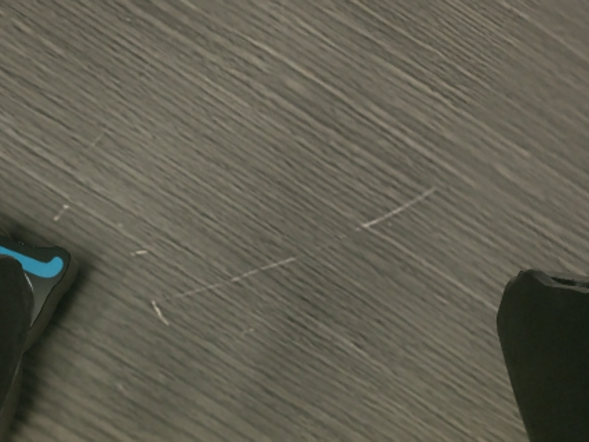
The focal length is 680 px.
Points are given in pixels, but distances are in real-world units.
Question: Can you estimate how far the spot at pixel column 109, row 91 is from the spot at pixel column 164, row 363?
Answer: 3.3 inches

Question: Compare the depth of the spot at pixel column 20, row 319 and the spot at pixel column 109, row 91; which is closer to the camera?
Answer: The spot at pixel column 20, row 319

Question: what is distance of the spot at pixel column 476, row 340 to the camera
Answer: 8.3 inches

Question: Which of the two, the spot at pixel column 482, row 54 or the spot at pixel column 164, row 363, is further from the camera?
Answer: The spot at pixel column 482, row 54

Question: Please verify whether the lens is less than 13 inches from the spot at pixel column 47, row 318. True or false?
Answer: True

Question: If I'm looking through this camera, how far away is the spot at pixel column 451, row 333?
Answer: 8.3 inches

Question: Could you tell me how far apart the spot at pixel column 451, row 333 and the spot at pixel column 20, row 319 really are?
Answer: 5.6 inches

